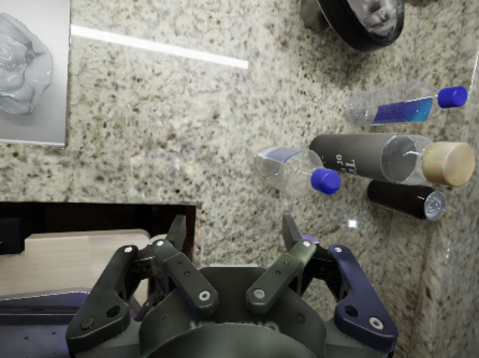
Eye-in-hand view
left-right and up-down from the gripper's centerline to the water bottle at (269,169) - Right by 5.3 cm; up by 0.3 cm.
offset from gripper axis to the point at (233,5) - Left by 0.3 cm; up by 26.8 cm.
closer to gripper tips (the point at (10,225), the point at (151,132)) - The point at (151,132).
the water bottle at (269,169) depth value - 33.0 cm.
